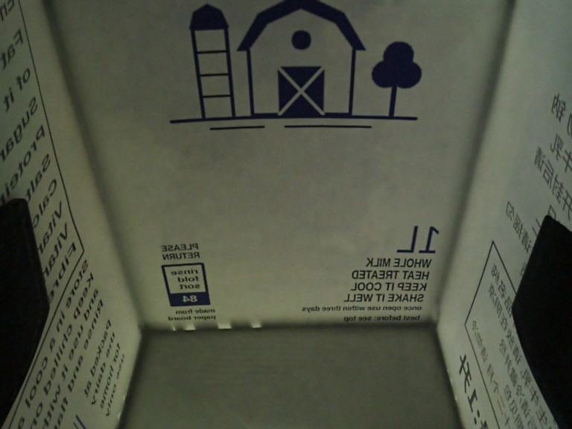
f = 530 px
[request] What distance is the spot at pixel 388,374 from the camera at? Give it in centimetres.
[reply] That's 12.3 cm.
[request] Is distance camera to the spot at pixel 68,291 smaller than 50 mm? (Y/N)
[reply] N
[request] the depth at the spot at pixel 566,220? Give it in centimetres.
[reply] Depth: 6.4 cm.
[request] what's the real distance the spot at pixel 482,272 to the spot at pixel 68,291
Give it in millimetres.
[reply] My estimate is 74 mm.
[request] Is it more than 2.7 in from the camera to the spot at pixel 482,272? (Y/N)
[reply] Y
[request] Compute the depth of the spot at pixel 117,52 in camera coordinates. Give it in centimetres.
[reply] Close to 8.5 cm.
